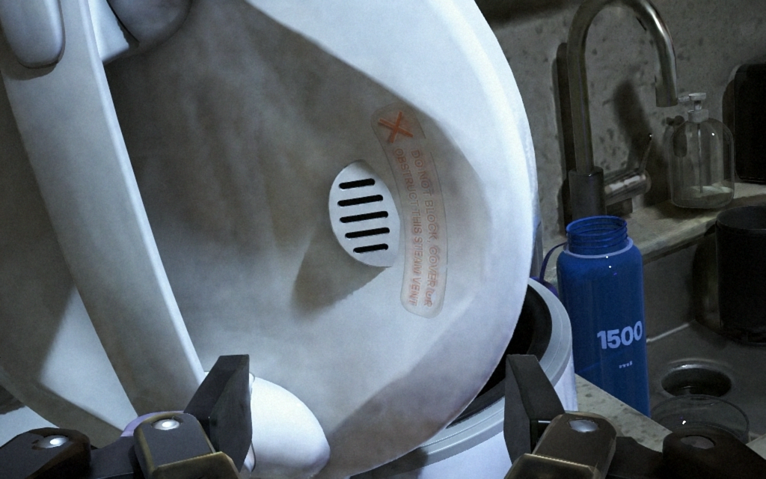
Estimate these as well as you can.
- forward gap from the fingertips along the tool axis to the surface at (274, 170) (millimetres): 81
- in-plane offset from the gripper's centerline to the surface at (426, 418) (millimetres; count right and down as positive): +18, +52
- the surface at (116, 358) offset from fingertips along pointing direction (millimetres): 73
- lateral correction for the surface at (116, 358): left
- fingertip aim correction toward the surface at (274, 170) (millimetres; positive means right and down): -35, -44
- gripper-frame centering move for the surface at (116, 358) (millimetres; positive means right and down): -90, +21
